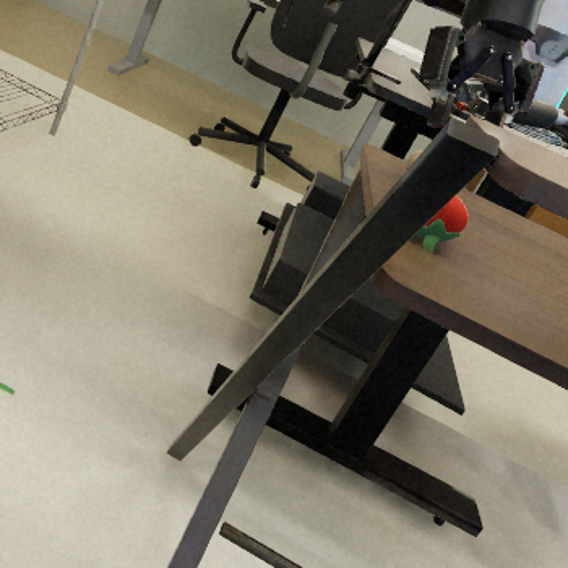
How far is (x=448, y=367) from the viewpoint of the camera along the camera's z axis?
5.800ft

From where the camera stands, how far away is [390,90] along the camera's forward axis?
1025mm

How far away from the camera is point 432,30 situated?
683mm

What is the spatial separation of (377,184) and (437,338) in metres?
0.614

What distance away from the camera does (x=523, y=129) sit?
45.64 inches

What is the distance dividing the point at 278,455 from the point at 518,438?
33.79 inches

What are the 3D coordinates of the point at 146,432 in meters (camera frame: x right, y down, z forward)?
(-0.274, 0.280, 1.273)

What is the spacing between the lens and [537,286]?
26.49 inches

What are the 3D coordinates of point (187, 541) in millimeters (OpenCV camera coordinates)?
(-126, 302, 832)

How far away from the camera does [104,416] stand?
1.245 m

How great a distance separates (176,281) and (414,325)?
0.732 metres

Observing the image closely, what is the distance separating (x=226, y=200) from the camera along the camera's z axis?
8.010ft

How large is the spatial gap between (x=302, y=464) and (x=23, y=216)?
3.082ft

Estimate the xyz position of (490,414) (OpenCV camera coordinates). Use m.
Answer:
(0.552, 0.337, 2.040)

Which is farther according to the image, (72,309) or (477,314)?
(72,309)

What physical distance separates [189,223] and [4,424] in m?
1.124

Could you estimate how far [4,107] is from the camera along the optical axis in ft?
7.107

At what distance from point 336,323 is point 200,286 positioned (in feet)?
1.377

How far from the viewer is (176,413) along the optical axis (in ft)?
4.459
